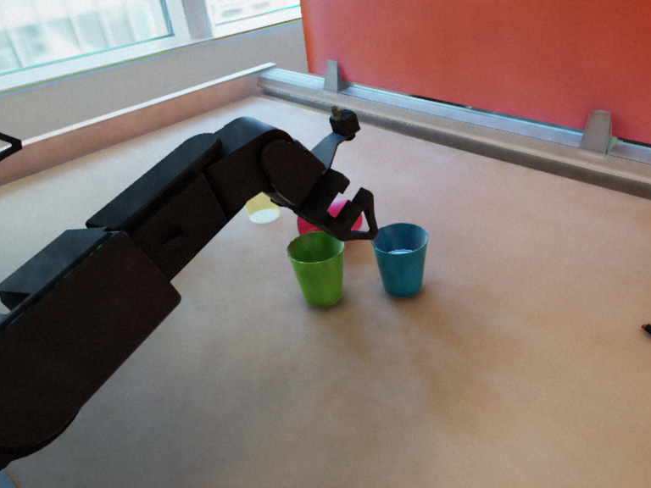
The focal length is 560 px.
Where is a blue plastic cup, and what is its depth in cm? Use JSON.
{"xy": [399, 246], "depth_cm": 80.8}
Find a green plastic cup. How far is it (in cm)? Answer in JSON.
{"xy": [323, 275], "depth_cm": 74.0}
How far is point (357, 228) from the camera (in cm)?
91.4
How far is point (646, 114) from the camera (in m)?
0.972
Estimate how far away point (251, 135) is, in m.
0.570
